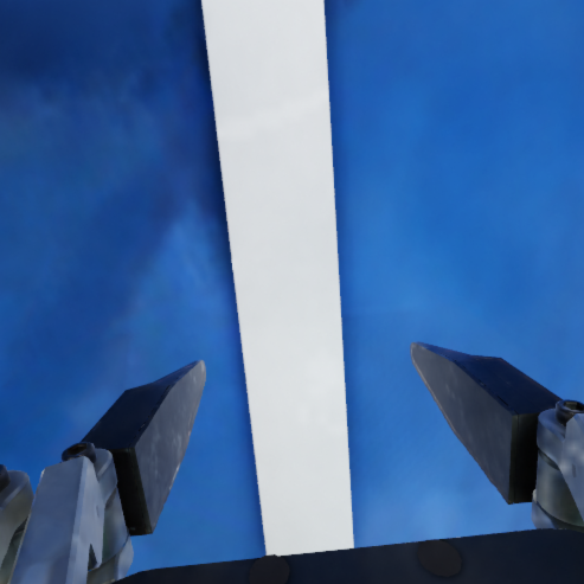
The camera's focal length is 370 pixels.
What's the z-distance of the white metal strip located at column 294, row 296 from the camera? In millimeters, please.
166
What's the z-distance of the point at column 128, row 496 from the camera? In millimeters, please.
73
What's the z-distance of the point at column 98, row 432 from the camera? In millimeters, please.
77
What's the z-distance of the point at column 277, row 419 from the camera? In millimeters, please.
178
